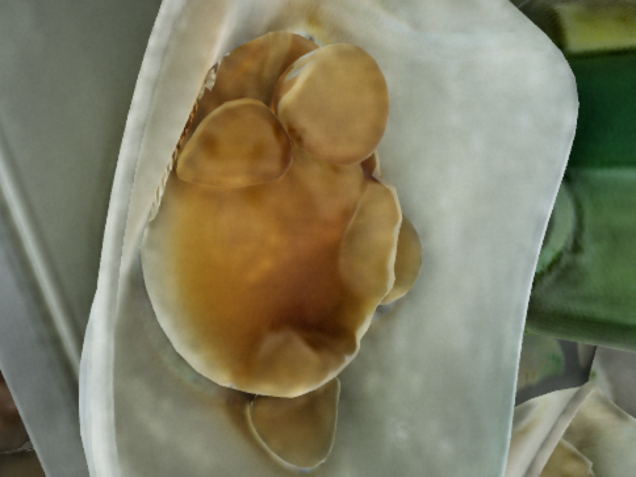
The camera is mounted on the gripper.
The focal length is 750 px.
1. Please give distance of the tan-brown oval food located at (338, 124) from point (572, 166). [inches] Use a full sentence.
The actual distance between the tan-brown oval food located at (338, 124) and point (572, 166) is close to 3.9 inches.
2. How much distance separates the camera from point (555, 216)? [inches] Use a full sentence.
From the viewpoint of this photo, point (555, 216) is 9.9 inches away.
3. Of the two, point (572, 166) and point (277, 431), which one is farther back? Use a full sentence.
Ranking point (572, 166) and point (277, 431) by depth, the farther comes out as point (572, 166).
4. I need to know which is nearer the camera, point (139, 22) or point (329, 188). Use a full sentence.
For point (139, 22) versus point (329, 188), closer to the camera is point (139, 22).
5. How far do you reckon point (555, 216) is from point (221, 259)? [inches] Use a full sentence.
Point (555, 216) and point (221, 259) are 5.1 inches apart.
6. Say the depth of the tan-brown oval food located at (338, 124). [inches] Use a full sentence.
In camera coordinates, the tan-brown oval food located at (338, 124) has a depth of 7.0 inches.
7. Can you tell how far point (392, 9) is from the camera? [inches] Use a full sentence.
Along the camera's viewing axis, point (392, 9) is 7.6 inches out.
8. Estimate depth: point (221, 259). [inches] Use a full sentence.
In this image, the depth of point (221, 259) is roughly 6.5 inches.
